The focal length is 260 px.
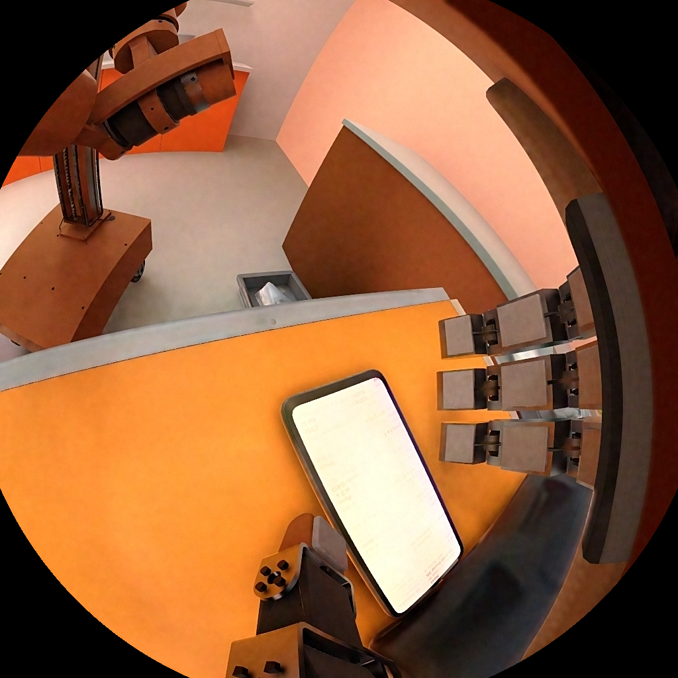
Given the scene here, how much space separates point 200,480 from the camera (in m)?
0.104

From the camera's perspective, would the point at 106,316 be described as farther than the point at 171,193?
No

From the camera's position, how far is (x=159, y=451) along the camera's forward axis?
10.0 cm

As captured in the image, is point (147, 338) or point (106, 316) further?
point (106, 316)

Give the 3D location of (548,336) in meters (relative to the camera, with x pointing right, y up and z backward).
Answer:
(0.117, 0.001, -0.109)

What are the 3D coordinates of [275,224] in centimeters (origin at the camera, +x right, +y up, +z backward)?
(-41.8, 75.9, -153.5)

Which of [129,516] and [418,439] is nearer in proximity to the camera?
[129,516]

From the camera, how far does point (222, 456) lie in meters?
0.116

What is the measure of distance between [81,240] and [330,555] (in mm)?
1129

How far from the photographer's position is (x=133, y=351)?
0.375 ft

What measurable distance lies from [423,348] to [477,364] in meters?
0.096

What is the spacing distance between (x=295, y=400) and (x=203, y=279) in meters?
1.194

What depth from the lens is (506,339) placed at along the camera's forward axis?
5.29 inches

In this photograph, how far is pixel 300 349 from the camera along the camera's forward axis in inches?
6.77

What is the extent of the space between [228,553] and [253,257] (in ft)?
4.609

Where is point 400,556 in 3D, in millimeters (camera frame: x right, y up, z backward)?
(39, -137, -116)

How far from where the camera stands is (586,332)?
0.277 feet

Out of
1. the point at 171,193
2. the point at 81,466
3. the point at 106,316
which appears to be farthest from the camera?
the point at 171,193

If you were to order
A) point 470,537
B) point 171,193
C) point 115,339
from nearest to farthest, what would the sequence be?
1. point 115,339
2. point 470,537
3. point 171,193

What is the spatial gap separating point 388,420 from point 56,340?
2.853 ft

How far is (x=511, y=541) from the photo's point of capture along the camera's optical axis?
0.390 ft

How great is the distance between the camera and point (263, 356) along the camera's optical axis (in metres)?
0.156

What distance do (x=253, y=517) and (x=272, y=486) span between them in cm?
2.1
